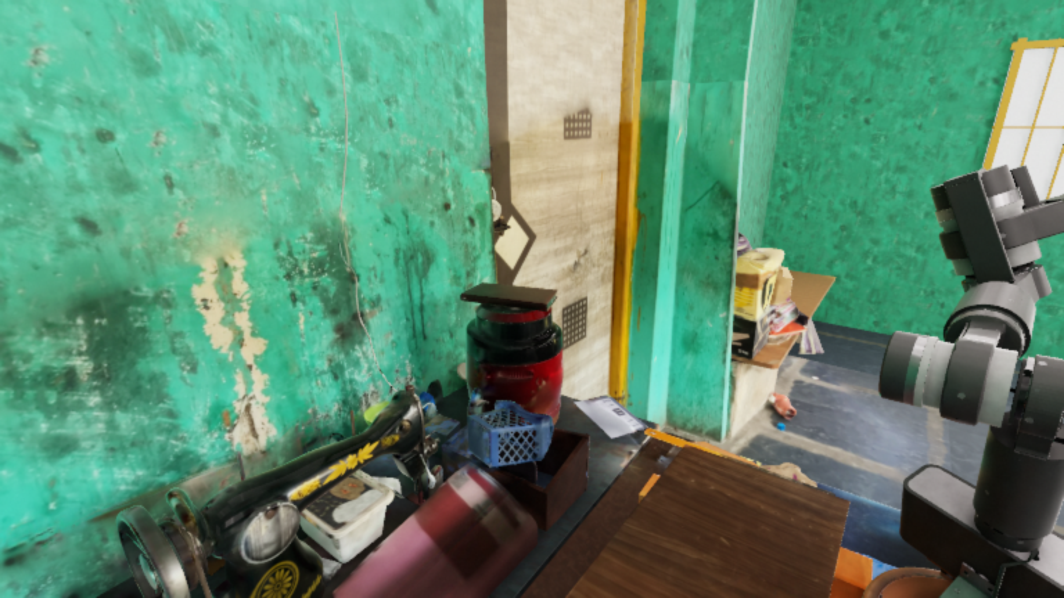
From this photo, how wide is the small blue plastic basket? A rough figure will do. Tell me briefly. Answer: Best guess: 13 cm.
Work out whether the flat rectangular packet at x=604, y=409 or the dark brown rectangular slab is the more distant one. Answer in a sentence. Answer: My answer is the flat rectangular packet.
